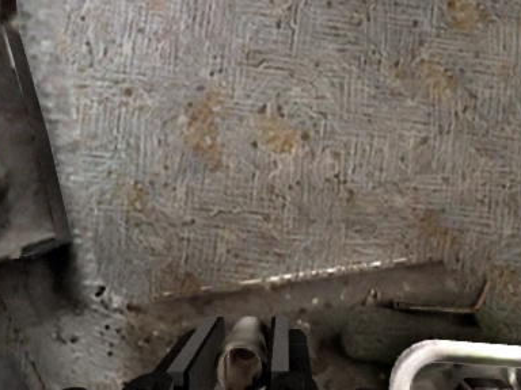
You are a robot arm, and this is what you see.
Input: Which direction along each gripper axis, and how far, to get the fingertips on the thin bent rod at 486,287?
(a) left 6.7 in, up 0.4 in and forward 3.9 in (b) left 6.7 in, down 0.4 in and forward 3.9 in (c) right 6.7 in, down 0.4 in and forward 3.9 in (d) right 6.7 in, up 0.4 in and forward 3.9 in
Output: (c) right 6.7 in, down 0.4 in and forward 3.9 in
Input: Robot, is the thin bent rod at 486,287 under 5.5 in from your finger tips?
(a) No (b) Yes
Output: (a) No
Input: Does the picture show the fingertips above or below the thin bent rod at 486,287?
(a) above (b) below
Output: (b) below
